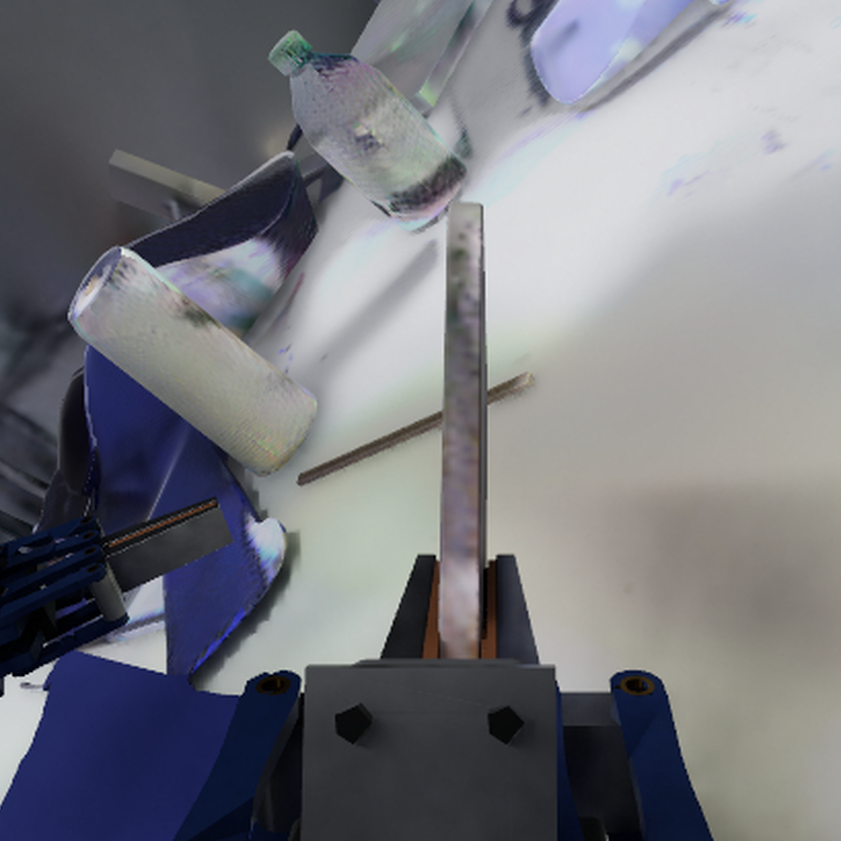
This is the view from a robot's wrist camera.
Hand cam up/down from the gripper axis for the point at column 763, row 144 = up
side shift to align with the point at column 776, row 140 (millimetres; use signs: + is right) = 165
left or right from the jaws to the point at column 763, row 144 = right
the point at column 776, row 140 depth along approach from the fingertips (millimetres) = 346
fingertip advance needed to reach the point at column 763, row 144 (millimetres) = 351
Wrist image vertical direction from the gripper's centerline for the point at column 776, row 140 = up
